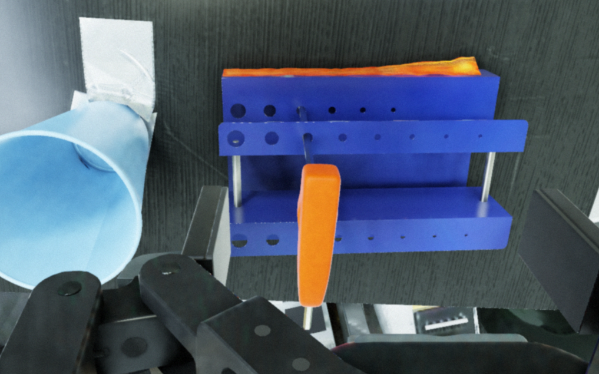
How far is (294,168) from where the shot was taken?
0.402 m

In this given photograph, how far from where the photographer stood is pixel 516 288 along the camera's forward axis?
0.464 meters

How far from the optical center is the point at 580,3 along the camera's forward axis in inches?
14.63

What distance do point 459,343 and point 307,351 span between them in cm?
2.8

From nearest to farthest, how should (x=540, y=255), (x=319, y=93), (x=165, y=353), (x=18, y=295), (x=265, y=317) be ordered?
1. (x=265, y=317)
2. (x=165, y=353)
3. (x=540, y=255)
4. (x=319, y=93)
5. (x=18, y=295)

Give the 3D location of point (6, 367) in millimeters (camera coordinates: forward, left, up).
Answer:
(79, 45, -28)

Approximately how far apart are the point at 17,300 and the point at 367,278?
4.634 ft

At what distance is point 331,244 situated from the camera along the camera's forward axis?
236 millimetres

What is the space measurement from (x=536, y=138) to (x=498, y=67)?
69 mm

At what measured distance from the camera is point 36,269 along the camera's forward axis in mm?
286

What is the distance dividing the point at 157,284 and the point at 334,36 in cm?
30.1

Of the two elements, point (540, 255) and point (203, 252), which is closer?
point (203, 252)

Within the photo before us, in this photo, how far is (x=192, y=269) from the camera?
103 millimetres

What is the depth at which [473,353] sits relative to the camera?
8.5 centimetres

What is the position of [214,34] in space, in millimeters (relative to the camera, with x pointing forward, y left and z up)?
(360, 59, 106)

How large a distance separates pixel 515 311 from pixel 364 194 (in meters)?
1.216

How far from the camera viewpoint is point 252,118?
356mm

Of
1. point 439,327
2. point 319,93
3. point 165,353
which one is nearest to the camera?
point 165,353

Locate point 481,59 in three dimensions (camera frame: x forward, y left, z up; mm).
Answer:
(382, -134, 93)

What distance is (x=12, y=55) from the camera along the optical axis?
355 mm

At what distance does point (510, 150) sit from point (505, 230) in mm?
56

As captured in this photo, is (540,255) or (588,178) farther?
(588,178)

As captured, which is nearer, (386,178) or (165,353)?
(165,353)
